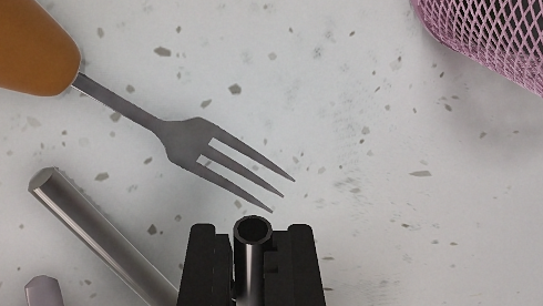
The range from the camera to the pink mesh utensil cup at <429, 8> is 20.3 cm.
The camera sees the surface at <243, 248> at a depth of 9.1 cm.
Along the camera's viewing axis, the surface at <143, 286> is 20.3 cm out.
